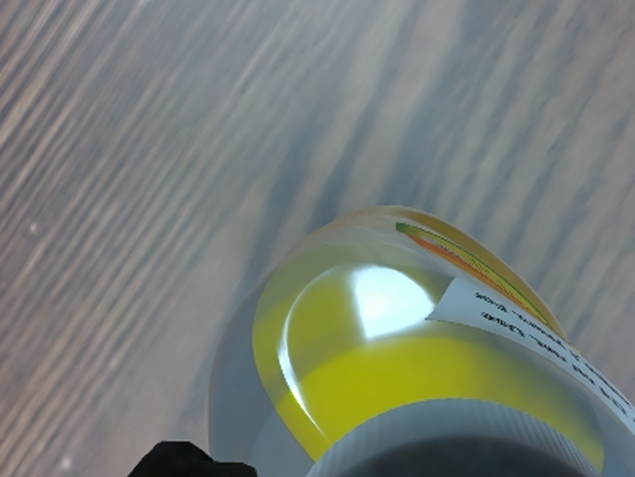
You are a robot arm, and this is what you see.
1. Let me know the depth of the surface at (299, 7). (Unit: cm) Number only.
28.6
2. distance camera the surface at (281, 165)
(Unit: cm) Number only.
28.7
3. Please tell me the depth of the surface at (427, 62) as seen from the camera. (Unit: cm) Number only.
28.5
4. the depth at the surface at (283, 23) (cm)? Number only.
28.7
